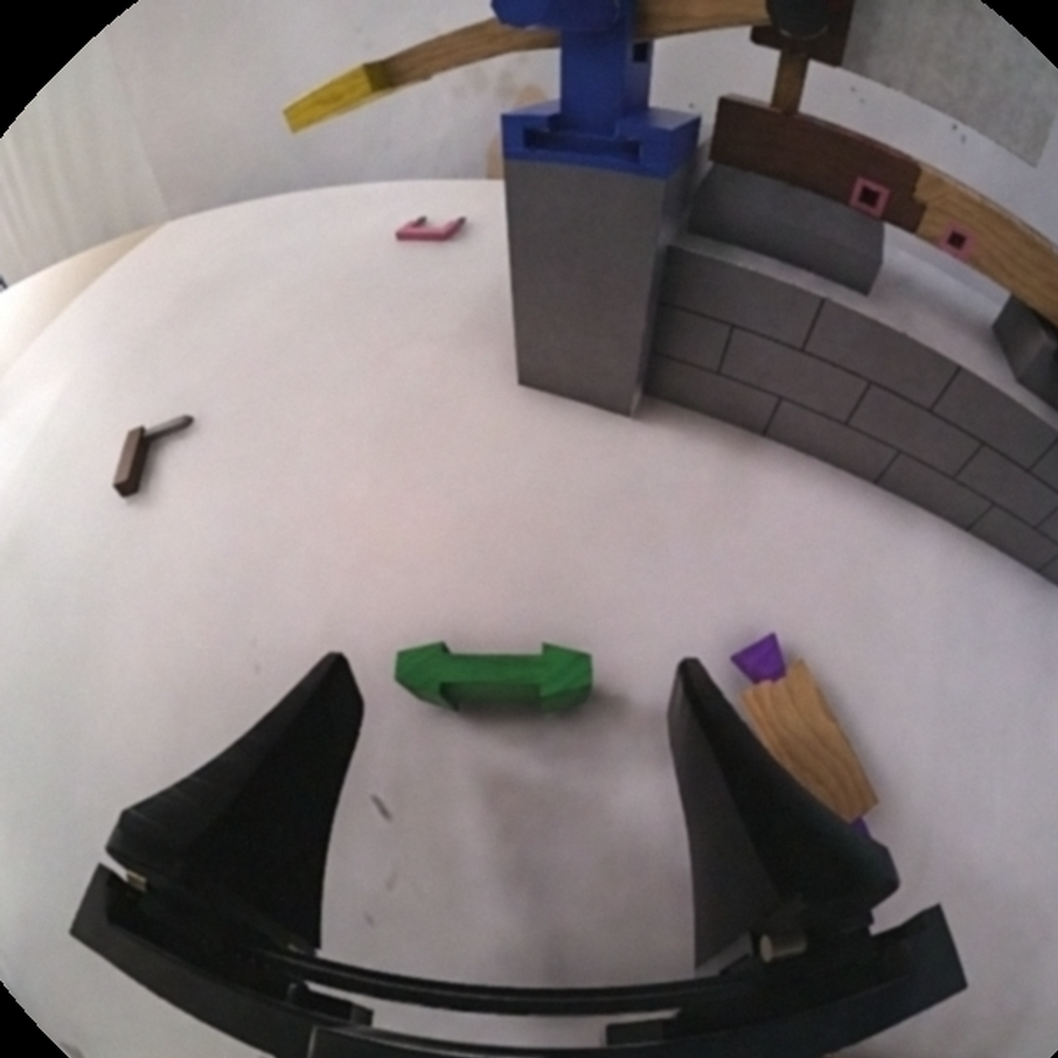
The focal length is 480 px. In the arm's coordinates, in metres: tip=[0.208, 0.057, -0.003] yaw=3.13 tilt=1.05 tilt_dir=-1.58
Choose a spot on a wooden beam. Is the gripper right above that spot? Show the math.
Wooden beam: pixel (1001, 261)
Where the gripper would land: (518, 709)
Error right in the picture ≈ 0.168 m
Error up in the picture ≈ 0.112 m
Picture right, in the arm's axes = (cos(yaw), sin(yaw)) = (cos(3.13), sin(3.13)) = (-1.000, 0.012)
Picture up, in the arm's axes = (-sin(yaw), cos(yaw)) = (-0.012, -1.000)
Move = error right * picture right + error up * picture up = 0.168 * (-1.000, 0.012) + 0.112 * (-0.012, -1.000) = (-0.169, -0.110) m
Goal = tip + move = (0.208, 0.057) + (-0.169, -0.110) = (0.039, -0.053) m
Distance to move = sqrt((-0.169)^2 + (-0.110)^2) = 0.202 m
Lined up (within 0.02 m)? 0.202 >= 0.02, so no
